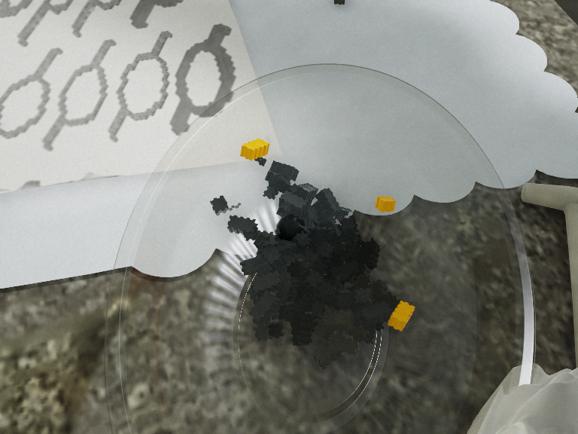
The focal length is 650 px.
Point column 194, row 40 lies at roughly 42.6 cm from the camera.
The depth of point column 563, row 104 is 40.7 cm.
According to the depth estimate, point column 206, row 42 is 42.5 cm from the camera.
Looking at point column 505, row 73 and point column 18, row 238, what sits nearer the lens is point column 18, row 238.
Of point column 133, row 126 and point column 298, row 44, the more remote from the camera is point column 298, row 44.
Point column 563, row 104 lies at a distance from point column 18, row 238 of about 33.1 cm.
